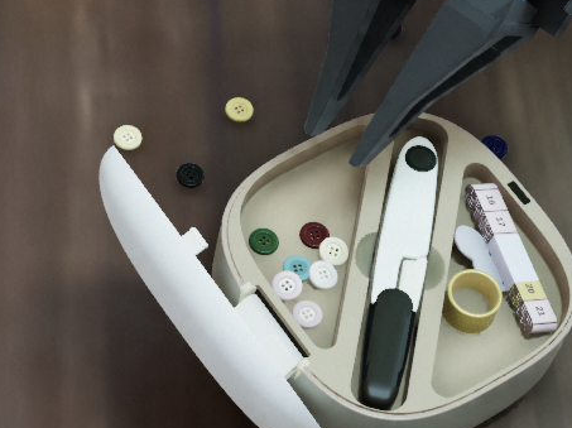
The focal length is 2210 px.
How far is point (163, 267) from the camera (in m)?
0.689
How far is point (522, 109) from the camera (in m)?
0.899
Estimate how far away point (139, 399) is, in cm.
80.9
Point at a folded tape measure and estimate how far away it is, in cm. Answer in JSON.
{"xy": [534, 309], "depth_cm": 79.6}
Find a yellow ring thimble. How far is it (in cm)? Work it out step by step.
Location: (484, 288)
Edges: (458, 329), (484, 272)
Span in pixels = sqrt((484 - 458)**2 + (329 - 272)**2) = 63 px
Real span ~ 2.3 cm
Distance = focal length * real span / span in pixels = 2210 * 2.3 / 63 = 80.7 cm
